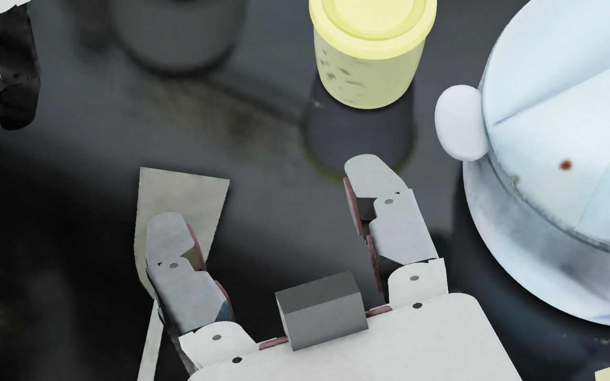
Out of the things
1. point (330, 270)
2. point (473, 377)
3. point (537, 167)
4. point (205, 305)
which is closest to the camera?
point (473, 377)

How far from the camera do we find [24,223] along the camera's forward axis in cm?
137.0

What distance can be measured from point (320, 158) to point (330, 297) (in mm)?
318

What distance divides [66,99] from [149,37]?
0.072 metres

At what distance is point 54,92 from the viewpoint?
1416 millimetres

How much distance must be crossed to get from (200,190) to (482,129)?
0.193 metres

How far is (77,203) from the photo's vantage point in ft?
4.520

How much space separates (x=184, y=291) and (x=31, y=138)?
270 millimetres

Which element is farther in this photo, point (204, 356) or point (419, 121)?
point (419, 121)

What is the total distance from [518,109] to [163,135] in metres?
0.244

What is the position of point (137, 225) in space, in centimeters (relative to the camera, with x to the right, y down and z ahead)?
(-10.5, 2.2, 136.8)

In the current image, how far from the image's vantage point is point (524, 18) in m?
1.330

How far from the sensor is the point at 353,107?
141.8 cm

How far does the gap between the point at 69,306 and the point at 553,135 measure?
1.041 ft

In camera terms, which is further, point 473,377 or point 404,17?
point 404,17

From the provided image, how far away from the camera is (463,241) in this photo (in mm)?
1375

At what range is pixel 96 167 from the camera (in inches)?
54.75

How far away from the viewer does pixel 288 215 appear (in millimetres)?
1379

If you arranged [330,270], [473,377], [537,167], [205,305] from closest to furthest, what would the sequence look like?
1. [473,377]
2. [205,305]
3. [537,167]
4. [330,270]

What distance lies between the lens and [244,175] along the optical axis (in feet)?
4.566

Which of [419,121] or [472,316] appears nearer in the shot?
[472,316]

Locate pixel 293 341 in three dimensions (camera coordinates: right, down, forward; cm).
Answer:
(-0.6, 7.6, 109.4)

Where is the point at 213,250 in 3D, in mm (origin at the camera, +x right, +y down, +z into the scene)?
(-57, 38, 1365)
